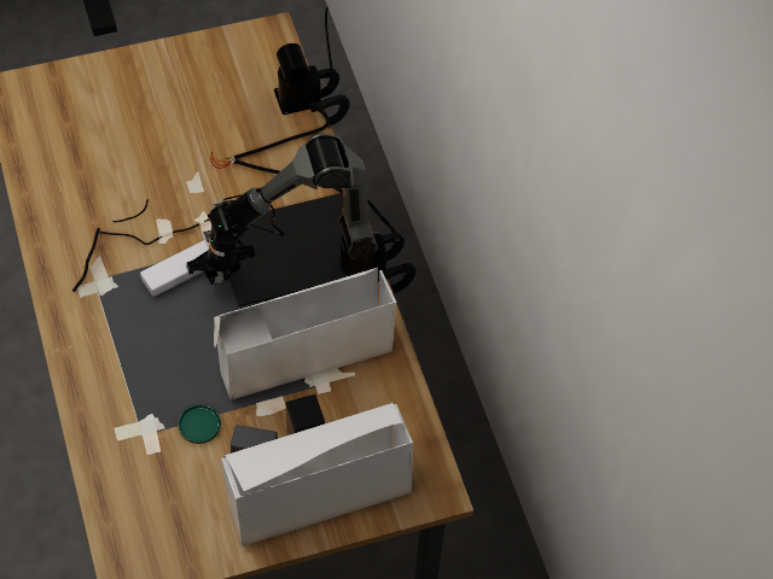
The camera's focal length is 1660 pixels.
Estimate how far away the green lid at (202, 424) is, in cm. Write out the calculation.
Real size ≈ 8.7 cm
Endpoints: (177, 424), (221, 424)
Apparent size = 221 − 177 = 44 px
Distance = focal length × real size ÷ apparent size = 1660 × 8.7 ÷ 44 = 328.2 cm
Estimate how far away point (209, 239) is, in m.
3.382
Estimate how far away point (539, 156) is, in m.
3.253
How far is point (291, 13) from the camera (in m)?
4.947
